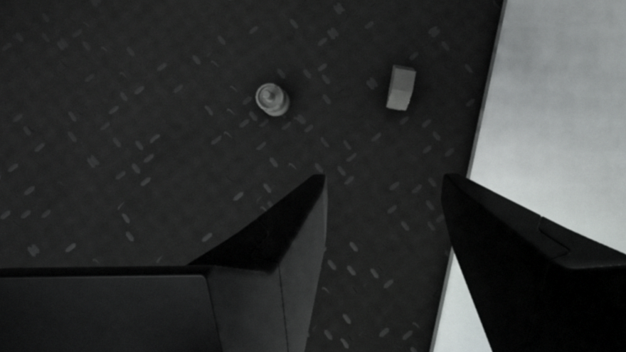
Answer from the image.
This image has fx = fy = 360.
**How broad is the small stepped cylinder at x=274, y=100?
A: 0.03 m
B: 0.02 m**
B

**Where along the depth axis is the small stepped cylinder at x=274, y=100, counting from the camera?
A: 0.33 m
B: 0.17 m**
B

